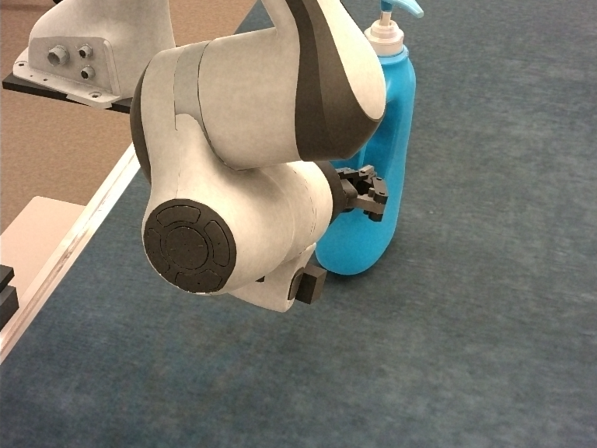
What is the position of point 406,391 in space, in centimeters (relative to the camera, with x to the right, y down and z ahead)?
(10.0, 15.5, 100.7)

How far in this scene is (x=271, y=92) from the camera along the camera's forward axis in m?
0.725

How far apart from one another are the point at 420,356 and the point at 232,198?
0.372 metres

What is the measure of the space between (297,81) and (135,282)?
0.462 m

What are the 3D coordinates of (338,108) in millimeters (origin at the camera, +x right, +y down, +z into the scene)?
(26, -76, 718)

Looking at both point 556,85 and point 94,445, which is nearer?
point 94,445

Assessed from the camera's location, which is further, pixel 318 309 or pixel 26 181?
pixel 26 181

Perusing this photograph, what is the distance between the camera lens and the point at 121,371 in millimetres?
1017

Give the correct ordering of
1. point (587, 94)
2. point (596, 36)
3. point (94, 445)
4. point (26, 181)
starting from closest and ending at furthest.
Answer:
point (94, 445), point (587, 94), point (596, 36), point (26, 181)

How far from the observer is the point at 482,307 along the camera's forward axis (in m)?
1.103

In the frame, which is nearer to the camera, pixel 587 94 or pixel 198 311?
pixel 198 311

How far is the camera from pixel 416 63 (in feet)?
4.934

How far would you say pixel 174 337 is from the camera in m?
1.056

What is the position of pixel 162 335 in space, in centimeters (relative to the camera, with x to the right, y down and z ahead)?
(-13.2, 10.8, 105.7)

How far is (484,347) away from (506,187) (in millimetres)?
278

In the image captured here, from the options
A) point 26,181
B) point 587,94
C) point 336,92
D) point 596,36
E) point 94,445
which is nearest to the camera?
point 336,92

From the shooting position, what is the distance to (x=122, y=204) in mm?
1224

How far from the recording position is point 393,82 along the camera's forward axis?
1.019 metres

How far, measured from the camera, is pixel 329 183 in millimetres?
900

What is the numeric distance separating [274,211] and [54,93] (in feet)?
2.331

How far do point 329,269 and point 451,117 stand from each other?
0.366 meters

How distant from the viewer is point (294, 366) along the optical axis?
1.029m

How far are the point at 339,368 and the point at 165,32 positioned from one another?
565 millimetres
